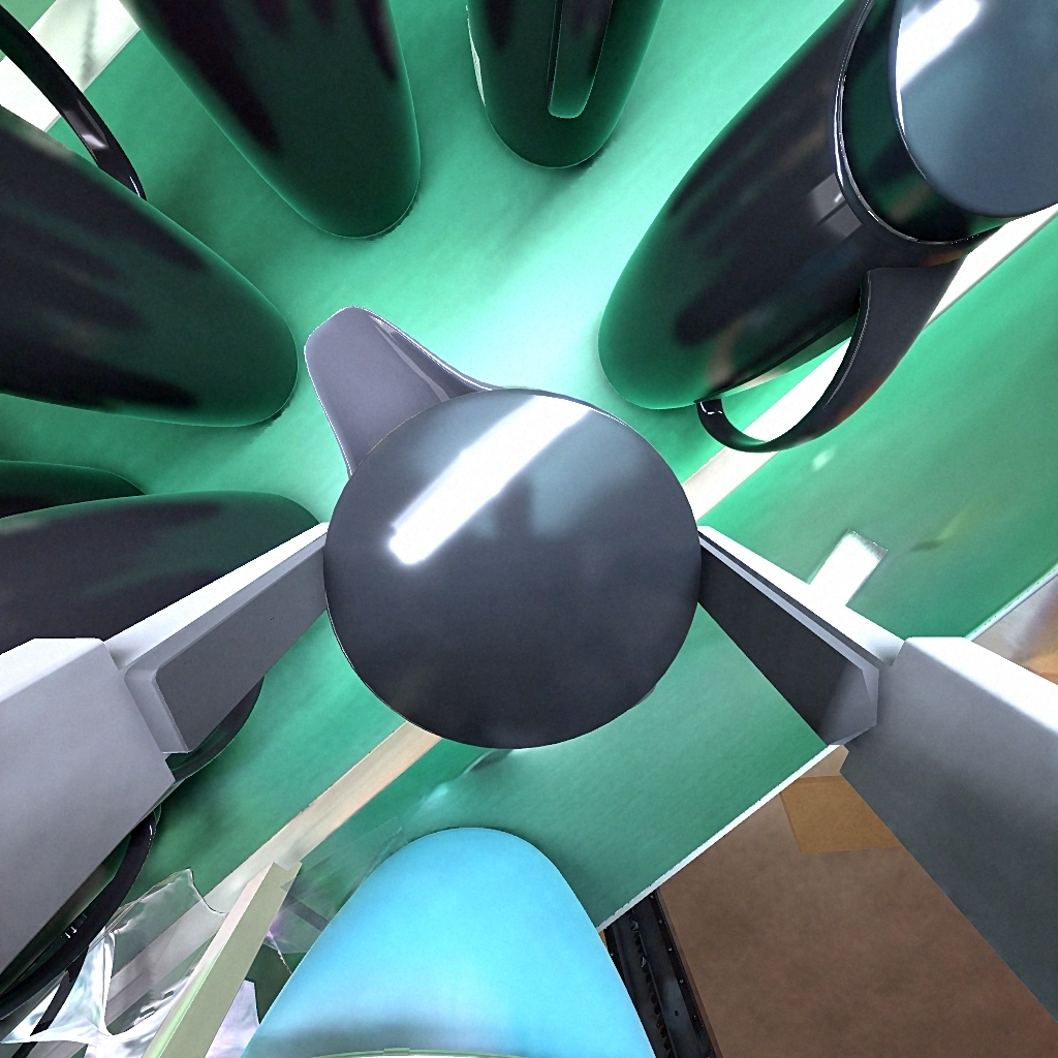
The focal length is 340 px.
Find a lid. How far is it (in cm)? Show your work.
Location: (444, 591)
Endpoints: (323, 568), (701, 568)
Size in pixels = 701 - 323 = 378 px
Real size ≈ 7.6 cm
Depth = focal length × real size / size in pixels = 340 × 7.6 / 378 = 6.8 cm
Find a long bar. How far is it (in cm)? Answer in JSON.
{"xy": [222, 961], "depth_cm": 28.0}
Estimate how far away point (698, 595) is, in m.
0.072
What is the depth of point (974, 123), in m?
0.084
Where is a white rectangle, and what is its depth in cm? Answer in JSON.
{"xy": [840, 565], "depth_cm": 35.0}
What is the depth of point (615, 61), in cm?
19.3
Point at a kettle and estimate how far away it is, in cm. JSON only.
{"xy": [138, 847], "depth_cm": 25.0}
